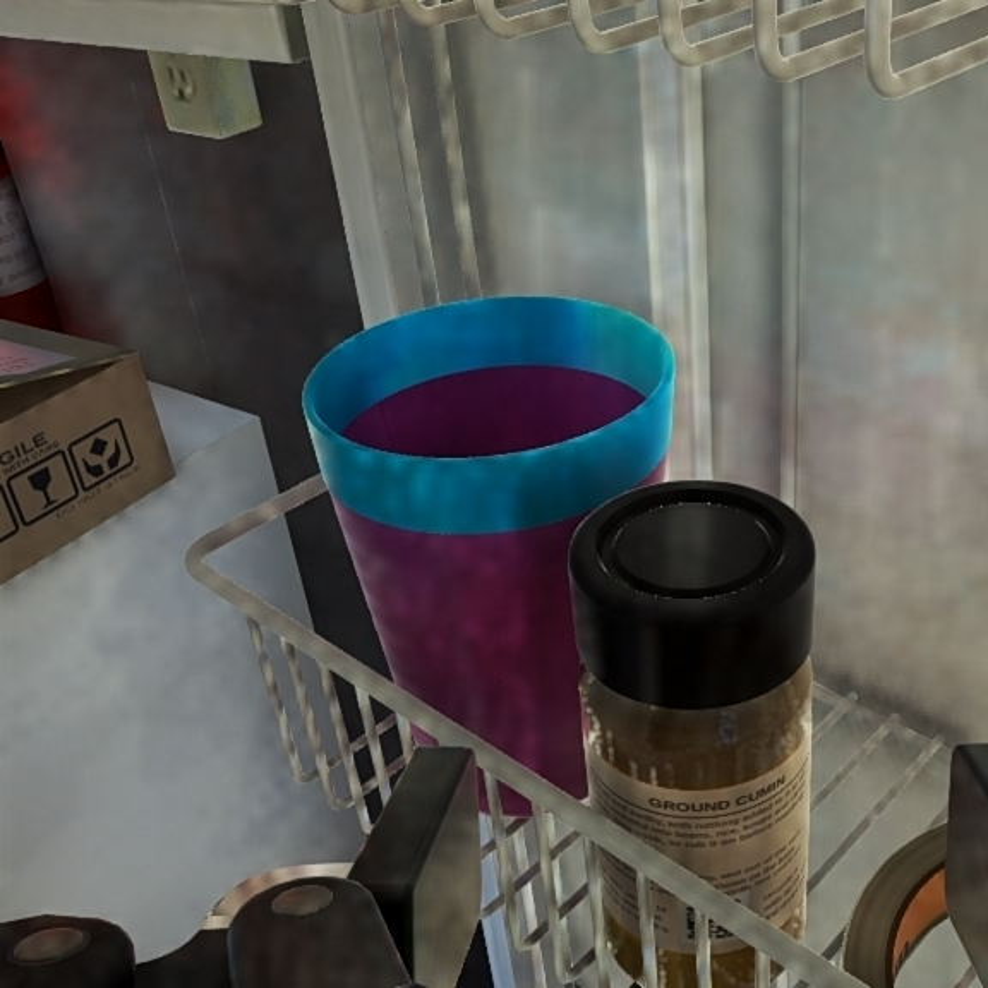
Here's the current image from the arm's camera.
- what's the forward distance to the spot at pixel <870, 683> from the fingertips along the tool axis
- 179 millimeters.
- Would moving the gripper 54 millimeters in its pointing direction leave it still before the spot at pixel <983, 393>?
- Yes.
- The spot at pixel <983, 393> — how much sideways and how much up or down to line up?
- Right by 65 millimeters, then up by 40 millimeters.
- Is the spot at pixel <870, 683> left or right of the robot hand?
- Right.
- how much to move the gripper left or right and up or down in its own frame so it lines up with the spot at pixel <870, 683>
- Right by 52 millimeters, then down by 44 millimeters.
